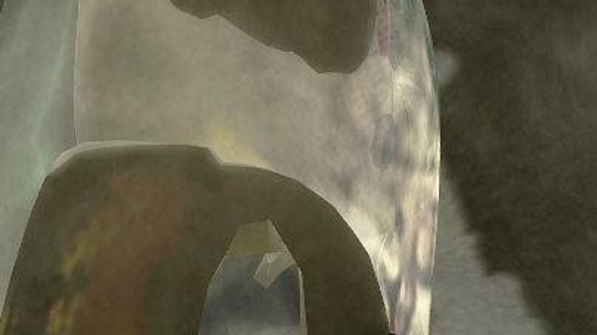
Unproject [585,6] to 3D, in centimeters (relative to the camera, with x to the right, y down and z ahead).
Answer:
(15.3, -8.5, 33.8)

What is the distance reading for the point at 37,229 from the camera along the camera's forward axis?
0.085 m

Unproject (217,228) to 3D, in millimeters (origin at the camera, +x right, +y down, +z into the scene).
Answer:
(-12, 9, 89)

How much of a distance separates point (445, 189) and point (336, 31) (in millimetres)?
448

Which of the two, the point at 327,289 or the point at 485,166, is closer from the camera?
the point at 327,289

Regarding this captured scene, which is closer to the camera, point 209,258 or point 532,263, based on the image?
point 209,258

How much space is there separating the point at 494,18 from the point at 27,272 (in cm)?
41.0

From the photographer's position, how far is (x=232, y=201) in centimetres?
9.6

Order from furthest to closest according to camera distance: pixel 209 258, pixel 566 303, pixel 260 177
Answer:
1. pixel 566 303
2. pixel 260 177
3. pixel 209 258

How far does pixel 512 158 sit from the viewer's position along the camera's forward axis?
0.540m

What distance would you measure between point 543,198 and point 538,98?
0.101 meters

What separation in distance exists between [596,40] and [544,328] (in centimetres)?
30.3

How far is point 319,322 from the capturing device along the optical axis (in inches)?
3.42

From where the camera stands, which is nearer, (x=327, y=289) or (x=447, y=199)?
(x=327, y=289)

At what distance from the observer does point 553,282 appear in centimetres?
53.6

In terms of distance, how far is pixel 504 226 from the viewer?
1.832ft

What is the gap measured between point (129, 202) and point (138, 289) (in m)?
0.015

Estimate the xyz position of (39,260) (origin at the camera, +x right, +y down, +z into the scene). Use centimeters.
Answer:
(-3.7, 1.3, 8.1)

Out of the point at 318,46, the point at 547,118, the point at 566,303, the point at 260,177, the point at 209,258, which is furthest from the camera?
the point at 566,303

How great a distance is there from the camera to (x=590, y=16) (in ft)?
1.114

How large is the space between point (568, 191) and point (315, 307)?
1.455 ft

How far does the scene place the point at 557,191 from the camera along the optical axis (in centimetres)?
49.7

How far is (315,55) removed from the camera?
0.141 m
